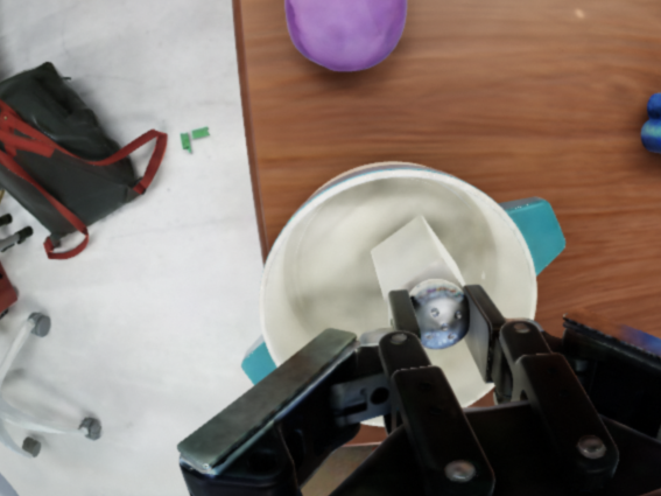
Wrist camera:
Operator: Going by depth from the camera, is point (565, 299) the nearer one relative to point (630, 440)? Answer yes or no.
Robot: No.
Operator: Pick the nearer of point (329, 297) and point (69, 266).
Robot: Point (329, 297).
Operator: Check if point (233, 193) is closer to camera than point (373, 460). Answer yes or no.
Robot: No.
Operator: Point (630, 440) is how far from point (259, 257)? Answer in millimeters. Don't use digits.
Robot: One thousand eleven millimetres.
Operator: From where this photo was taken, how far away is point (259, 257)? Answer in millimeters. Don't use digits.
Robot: One thousand fifty-nine millimetres.
